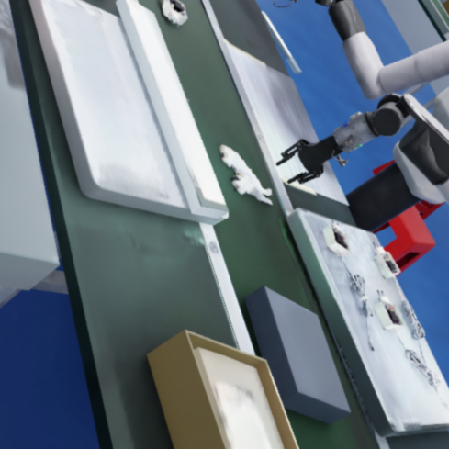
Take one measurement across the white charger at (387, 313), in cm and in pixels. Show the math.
Physical size ≈ 10.1 cm
Endpoints: (377, 291), (395, 331)
Apparent size = sqrt((395 - 377)^2 + (331 - 291)^2) = 44 px
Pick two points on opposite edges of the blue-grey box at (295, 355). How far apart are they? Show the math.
Physical size ≈ 23.9 cm
Endpoints: (274, 291), (318, 420)
Apparent size = sqrt((318 - 274)^2 + (420 - 291)^2) = 136 px
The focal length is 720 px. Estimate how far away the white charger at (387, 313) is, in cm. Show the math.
Distance = focal length * physical size / apparent size = 720 * 10.1 / 44 = 165.3 cm
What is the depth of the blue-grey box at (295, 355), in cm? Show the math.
Distance = focal length * physical size / apparent size = 720 * 23.9 / 136 = 126.5 cm
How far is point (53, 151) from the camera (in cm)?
115.9
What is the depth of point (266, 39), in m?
2.233
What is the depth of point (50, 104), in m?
1.226
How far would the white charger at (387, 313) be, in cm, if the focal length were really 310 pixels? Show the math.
Distance = focal length * physical size / apparent size = 310 * 10.1 / 44 = 71.2 cm
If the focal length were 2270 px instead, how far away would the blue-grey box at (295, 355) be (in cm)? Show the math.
Distance = focal length * physical size / apparent size = 2270 * 23.9 / 136 = 398.9 cm
